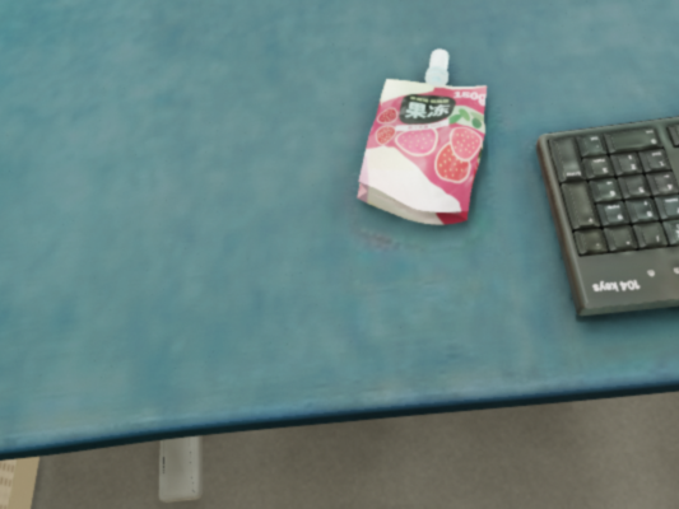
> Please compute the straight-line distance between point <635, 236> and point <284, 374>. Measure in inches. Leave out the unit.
9.8
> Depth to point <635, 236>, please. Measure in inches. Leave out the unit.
17.5
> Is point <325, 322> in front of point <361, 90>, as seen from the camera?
Yes.
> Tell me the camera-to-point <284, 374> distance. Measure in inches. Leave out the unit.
17.7
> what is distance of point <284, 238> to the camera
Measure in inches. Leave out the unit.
19.4
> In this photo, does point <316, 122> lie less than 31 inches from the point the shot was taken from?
Yes.
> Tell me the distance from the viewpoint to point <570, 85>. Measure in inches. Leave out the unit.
20.7
